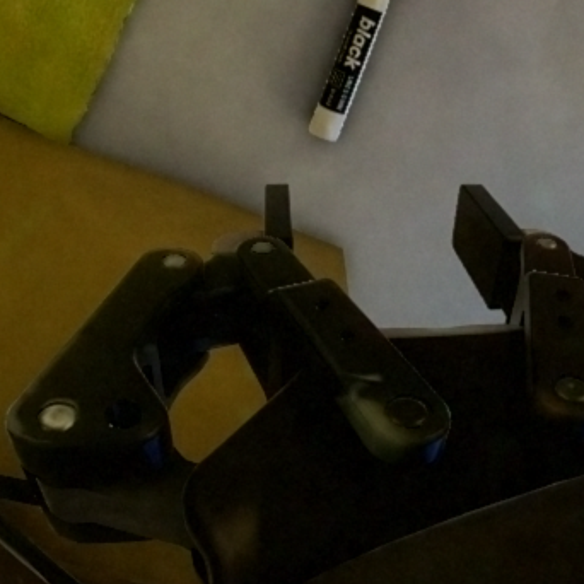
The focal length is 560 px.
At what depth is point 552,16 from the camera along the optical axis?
297mm

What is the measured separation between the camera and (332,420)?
8.2cm

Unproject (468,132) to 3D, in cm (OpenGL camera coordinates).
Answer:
(11.4, 9.8, -33.8)

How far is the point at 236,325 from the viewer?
12.1 cm

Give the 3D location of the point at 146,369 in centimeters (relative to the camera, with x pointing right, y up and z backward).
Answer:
(-2.6, -1.5, -10.0)

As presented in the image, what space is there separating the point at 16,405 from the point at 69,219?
218mm

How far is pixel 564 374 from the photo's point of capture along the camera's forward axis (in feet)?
0.26

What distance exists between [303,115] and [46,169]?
0.16 meters

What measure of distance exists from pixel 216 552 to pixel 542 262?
0.290 ft

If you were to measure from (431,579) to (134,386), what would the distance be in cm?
5.6

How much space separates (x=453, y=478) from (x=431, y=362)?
25 millimetres

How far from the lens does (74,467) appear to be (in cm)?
7.3

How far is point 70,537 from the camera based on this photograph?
83 millimetres

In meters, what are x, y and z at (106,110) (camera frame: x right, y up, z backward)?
(-0.117, 0.111, -0.326)

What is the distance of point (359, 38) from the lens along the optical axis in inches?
11.35

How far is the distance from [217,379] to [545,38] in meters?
0.28

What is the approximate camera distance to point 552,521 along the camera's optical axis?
0.04 meters

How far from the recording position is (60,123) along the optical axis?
32.6 centimetres
